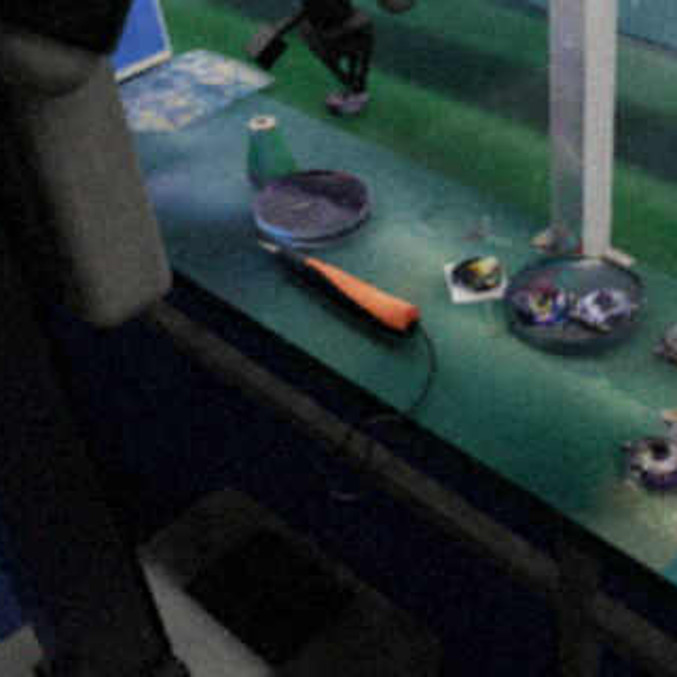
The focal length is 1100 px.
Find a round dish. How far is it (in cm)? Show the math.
Location: (320, 223)
Endpoints: (253, 208), (371, 208)
Size in pixels = 371 - 253 = 118 px
True size ≈ 13.6 cm
Depth = focal length · true size / size in pixels = 1100 · 13.6 / 118 = 126.8 cm
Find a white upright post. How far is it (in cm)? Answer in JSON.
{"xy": [584, 39], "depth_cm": 98.3}
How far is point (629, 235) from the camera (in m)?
1.18
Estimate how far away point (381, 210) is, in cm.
124.3
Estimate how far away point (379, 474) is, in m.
1.71
